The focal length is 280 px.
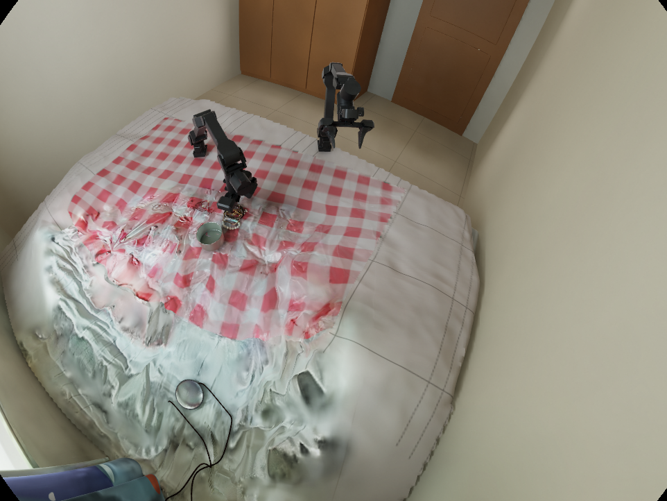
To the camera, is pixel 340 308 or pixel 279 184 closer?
pixel 340 308

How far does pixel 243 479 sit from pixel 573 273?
3.073 ft

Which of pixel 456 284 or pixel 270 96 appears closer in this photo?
pixel 456 284

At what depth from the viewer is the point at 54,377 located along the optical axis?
1.751ft

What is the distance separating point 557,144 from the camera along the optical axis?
75.2 cm

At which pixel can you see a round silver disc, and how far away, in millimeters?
[195, 394], 702 millimeters

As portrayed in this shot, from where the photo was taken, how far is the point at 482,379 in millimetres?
629

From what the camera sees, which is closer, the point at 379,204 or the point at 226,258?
the point at 226,258

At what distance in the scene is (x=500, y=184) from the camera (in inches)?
50.89

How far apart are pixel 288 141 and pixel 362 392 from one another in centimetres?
118.8

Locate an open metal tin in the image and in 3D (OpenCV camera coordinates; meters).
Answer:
(215, 245), at (-0.427, -0.019, 0.949)

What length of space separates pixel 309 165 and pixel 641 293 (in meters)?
1.269

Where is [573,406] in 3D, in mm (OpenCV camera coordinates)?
(399, 261, 291)

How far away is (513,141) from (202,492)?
6.902 ft

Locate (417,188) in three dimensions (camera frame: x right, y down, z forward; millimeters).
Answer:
(402, -299, 1285)

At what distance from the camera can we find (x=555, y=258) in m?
0.568

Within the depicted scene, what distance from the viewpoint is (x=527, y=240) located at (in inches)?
30.25

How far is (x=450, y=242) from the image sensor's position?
105.2 cm

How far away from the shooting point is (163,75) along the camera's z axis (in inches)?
71.72
